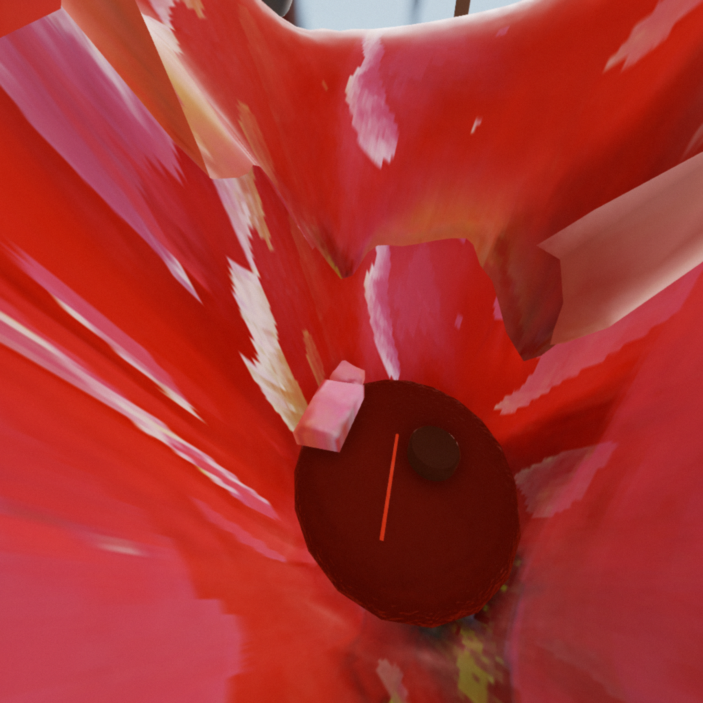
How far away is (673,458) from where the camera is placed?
8.7 cm

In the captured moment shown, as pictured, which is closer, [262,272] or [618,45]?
[618,45]

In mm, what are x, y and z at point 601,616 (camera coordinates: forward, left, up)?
(82, -88, -94)

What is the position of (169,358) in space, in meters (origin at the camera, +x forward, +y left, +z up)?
(0.091, 0.071, -0.003)

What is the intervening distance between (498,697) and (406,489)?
69 mm

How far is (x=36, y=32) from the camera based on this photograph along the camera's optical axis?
62 mm

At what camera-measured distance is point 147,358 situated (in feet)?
0.270

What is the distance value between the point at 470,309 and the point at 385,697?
0.187 meters

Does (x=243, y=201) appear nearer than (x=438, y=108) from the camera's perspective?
No

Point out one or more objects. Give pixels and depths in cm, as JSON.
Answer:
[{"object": "small pink block", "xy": [340, 410], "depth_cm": 15.3}]

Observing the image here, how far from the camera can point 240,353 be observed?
0.133 meters

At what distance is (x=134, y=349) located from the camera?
78mm

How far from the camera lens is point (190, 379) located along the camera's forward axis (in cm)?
10.0

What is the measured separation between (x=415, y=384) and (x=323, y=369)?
0.262 ft

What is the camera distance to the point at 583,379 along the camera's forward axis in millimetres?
125

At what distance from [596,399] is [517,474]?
78 mm

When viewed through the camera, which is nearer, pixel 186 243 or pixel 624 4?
pixel 624 4

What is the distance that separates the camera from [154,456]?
0.072 m
